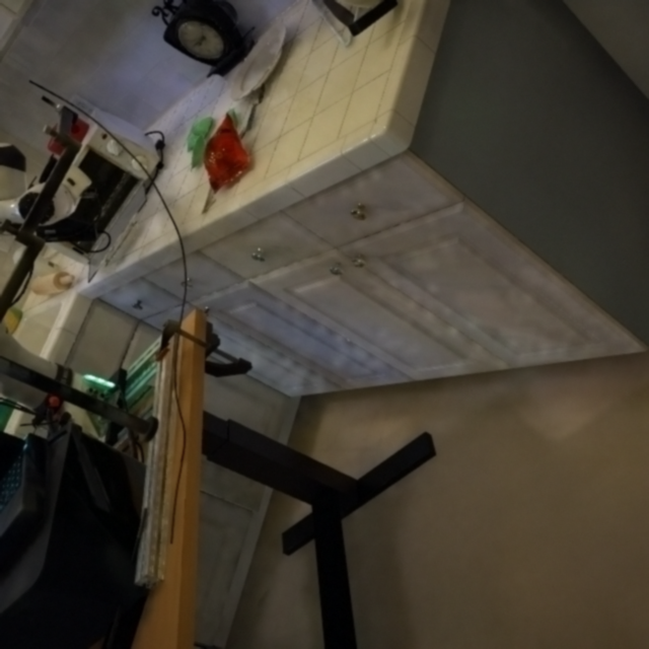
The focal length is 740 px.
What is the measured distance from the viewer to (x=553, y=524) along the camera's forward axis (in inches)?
65.28

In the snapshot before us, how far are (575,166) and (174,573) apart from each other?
1090 mm

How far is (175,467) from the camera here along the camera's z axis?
1419 mm

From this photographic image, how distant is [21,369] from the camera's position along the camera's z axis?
133.5 centimetres

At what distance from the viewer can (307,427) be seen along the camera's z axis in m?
2.58

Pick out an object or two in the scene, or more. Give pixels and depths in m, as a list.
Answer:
- black clock [204, 35]: 1.853 m
- cabinet door [327, 278]: 1.656 m
- red snack bag [221, 158]: 1.496 m

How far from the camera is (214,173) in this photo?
1.53 meters

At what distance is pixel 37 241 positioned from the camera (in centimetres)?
135.4

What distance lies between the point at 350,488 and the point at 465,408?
422 millimetres

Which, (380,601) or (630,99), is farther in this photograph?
(380,601)

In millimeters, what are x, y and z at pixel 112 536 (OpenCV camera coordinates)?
(-371, 371, 1284)

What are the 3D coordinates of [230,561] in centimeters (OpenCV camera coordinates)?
(-29.8, 75.1, 233.4)

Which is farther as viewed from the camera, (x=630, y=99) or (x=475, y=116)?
(x=630, y=99)

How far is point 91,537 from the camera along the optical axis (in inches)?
49.30

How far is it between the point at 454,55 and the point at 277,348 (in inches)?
42.12

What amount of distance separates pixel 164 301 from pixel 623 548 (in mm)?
1297

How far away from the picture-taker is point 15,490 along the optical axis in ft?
4.28

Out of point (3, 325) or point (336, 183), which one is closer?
point (336, 183)
